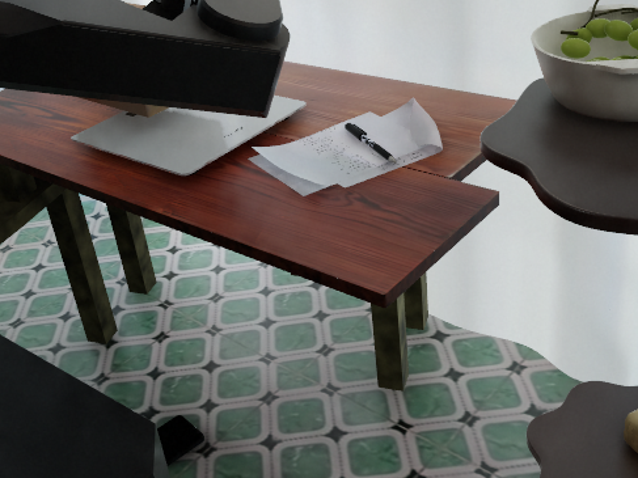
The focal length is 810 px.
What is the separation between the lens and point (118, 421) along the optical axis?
1083 mm

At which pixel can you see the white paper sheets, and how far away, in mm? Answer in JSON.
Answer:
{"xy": [404, 126], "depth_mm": 1161}

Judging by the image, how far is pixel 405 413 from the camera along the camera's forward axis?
1380mm

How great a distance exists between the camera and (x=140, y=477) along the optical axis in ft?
3.271

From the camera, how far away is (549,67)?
2.657 ft

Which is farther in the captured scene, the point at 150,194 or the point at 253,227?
the point at 150,194

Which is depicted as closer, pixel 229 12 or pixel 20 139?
pixel 229 12

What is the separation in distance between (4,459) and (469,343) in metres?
0.835

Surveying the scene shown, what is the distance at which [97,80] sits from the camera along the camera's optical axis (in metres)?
0.705

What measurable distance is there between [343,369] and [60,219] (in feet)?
1.930

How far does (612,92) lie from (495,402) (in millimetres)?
734

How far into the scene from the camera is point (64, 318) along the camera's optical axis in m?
1.704

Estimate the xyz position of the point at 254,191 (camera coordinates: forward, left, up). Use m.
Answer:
(1.045, 0.084, 0.062)

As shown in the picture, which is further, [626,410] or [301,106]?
[301,106]

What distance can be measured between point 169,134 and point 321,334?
0.566 meters

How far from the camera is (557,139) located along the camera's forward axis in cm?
78.3

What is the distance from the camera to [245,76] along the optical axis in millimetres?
737

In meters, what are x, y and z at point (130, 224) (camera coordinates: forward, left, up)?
(1.659, 0.392, 0.030)
